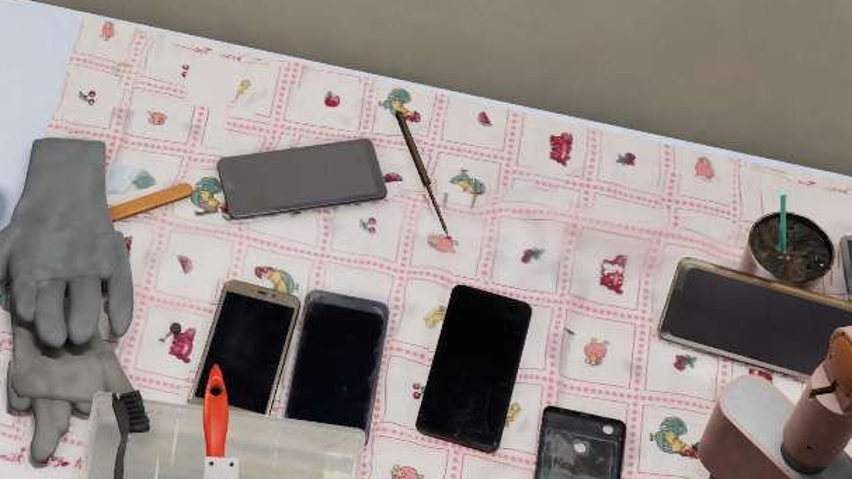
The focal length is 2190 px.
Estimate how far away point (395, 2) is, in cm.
213.6
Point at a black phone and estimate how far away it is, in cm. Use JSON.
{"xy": [477, 385], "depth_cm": 199.8}
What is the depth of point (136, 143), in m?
2.16
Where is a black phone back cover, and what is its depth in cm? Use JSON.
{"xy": [591, 468], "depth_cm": 195.8}
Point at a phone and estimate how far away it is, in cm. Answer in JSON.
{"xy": [344, 351], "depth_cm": 201.7}
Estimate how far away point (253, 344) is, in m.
2.02
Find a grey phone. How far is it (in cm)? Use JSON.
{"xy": [353, 181], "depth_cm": 213.0}
